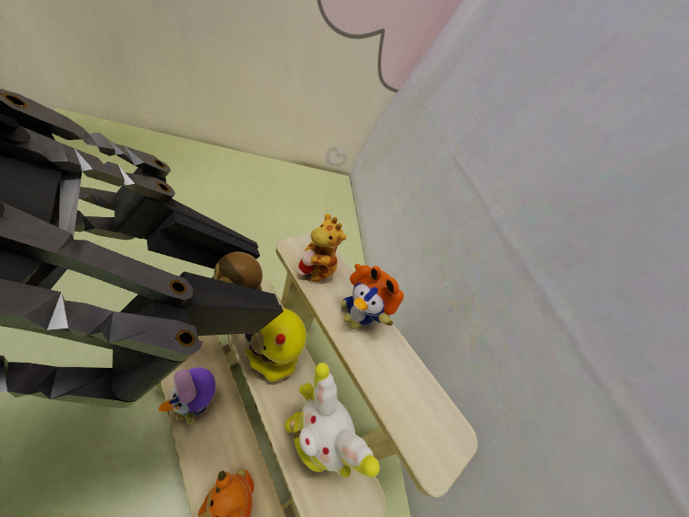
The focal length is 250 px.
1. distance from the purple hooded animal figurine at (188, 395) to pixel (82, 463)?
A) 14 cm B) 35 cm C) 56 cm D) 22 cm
A
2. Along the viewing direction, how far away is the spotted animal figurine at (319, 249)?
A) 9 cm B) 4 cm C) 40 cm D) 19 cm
D
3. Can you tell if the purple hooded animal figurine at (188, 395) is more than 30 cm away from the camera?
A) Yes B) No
B
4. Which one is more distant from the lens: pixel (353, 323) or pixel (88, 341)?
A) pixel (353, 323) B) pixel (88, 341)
A
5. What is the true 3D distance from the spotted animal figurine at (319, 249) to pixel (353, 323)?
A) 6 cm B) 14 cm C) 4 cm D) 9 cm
A
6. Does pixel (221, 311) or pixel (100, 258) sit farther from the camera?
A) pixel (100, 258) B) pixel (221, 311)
B
